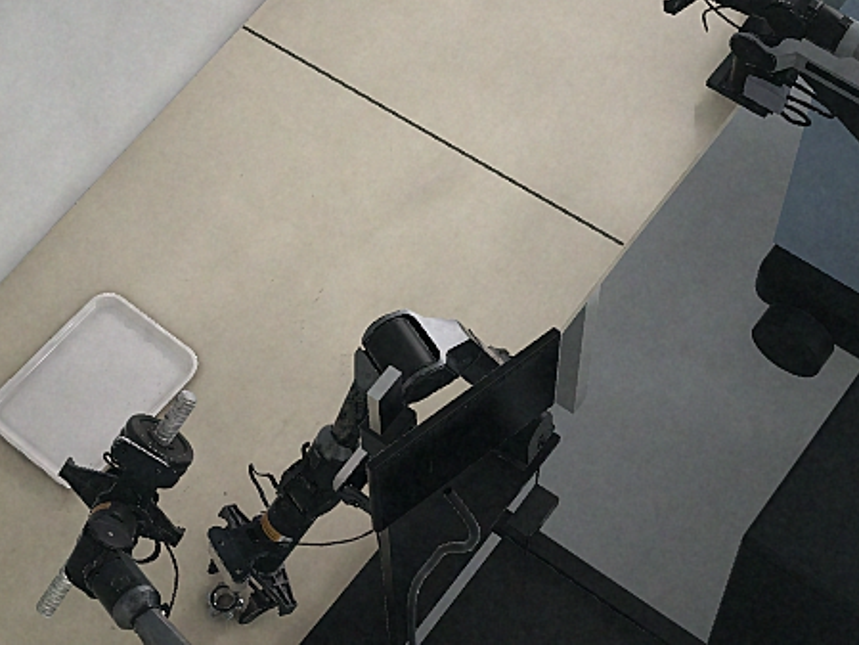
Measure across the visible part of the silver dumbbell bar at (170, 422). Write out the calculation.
True size ≈ 7.3 cm
Opposite edges: (158, 441), (192, 392)
Apparent size = √((192 - 158)² + (441 - 392)²) = 60 px
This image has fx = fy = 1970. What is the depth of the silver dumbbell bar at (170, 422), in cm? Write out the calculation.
Depth = focal length × true size / apparent size = 1970 × 7.3 / 60 = 239.7 cm
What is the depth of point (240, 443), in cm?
272.2
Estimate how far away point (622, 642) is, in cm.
255.1
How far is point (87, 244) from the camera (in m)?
2.89
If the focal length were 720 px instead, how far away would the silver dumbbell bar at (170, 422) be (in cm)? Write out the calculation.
Depth = focal length × true size / apparent size = 720 × 7.3 / 60 = 87.6 cm
